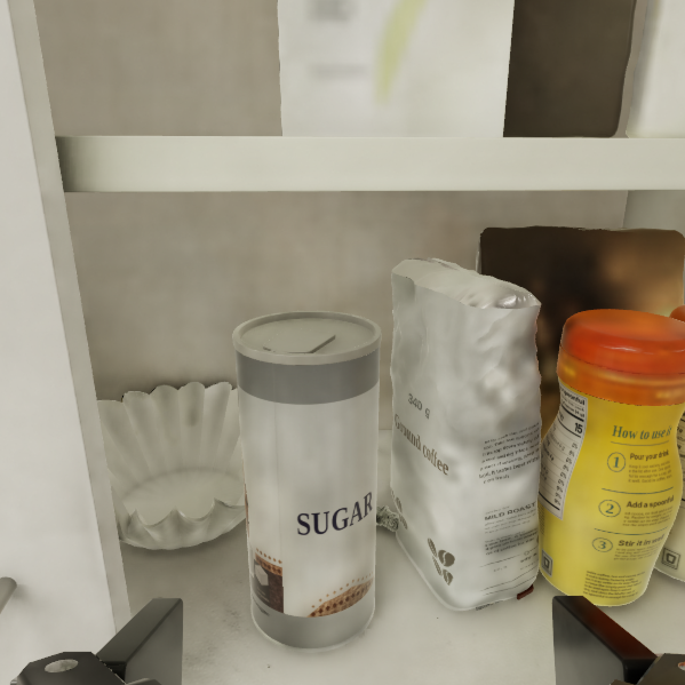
1. Can you tell how far the coffee bag seen at (484, 554) is from the camera, in cm? Tell me briefly.
About 34.5 centimeters.
2. the depth at the yellow canister seen at (599, 485), in cm? Tell me briefly.
It's 32.2 centimeters away.
3. Quick sanity check: the sugar container seen at (324, 413) more than 10 centimeters out from the camera? Write 1 for yes and 0 for no.
1
4. Let me know the depth of the surface at (31, 351). (Unit: cm) Tell me briefly.
It's 19.6 centimeters away.
5. Give me the range from the camera to the surface at (78, 41). (Unit: cm) Tell me briefly.
44.4 centimeters or so.
6. Out of the surface at (630, 582) and the surface at (236, 321), which one is the farther away? Tell me briefly.
That's the surface at (236, 321).
